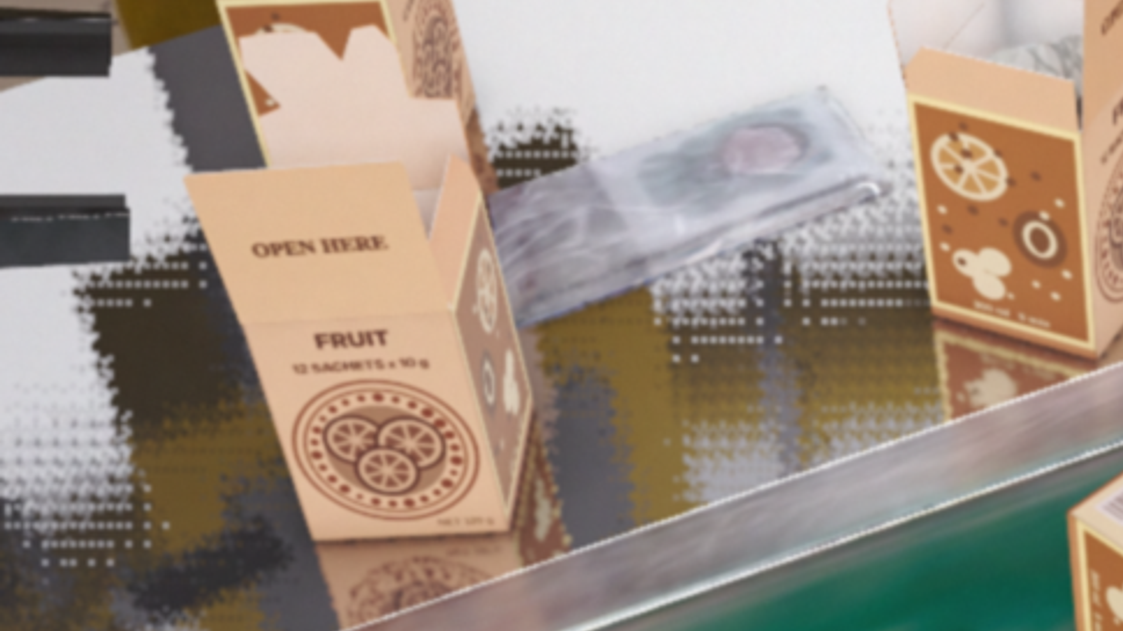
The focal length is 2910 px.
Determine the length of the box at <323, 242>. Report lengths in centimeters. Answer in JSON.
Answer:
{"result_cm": 18.3}
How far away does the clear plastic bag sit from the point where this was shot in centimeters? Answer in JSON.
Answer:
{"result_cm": 116.9}
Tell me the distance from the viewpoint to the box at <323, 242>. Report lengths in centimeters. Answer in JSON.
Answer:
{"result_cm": 95.0}
